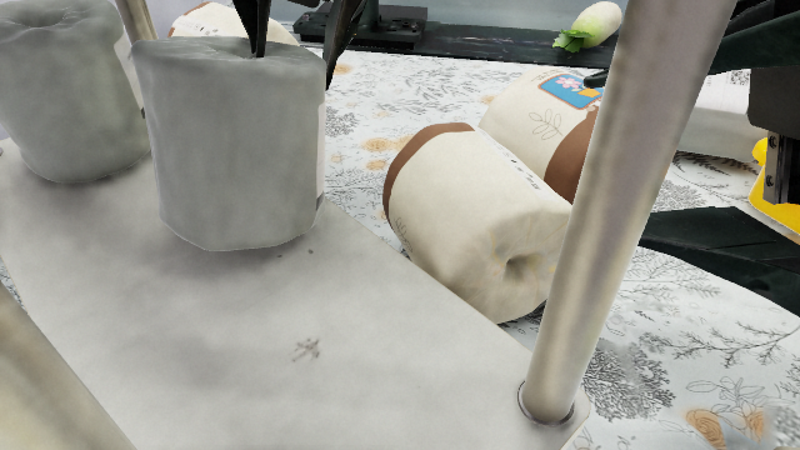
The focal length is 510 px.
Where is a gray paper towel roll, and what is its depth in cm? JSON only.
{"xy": [221, 111], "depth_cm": 26.6}
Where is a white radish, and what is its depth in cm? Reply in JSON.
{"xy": [596, 30], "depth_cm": 73.2}
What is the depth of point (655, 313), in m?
0.388
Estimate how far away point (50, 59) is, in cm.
35.0
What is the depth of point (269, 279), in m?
0.328
